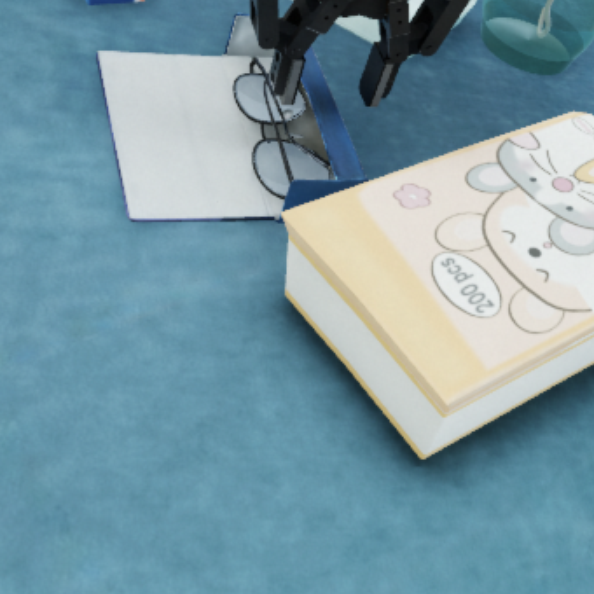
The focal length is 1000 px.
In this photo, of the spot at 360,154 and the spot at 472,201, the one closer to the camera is the spot at 472,201.
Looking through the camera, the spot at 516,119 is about 73.3 centimetres away.
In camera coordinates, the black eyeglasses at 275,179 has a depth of 62.0 centimetres.
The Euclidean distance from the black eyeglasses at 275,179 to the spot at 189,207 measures 6.2 centimetres.
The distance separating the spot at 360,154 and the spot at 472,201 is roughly 14.2 centimetres.
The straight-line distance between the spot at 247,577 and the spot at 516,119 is 42.3 centimetres.
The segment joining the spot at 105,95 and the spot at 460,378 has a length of 31.5 centimetres.
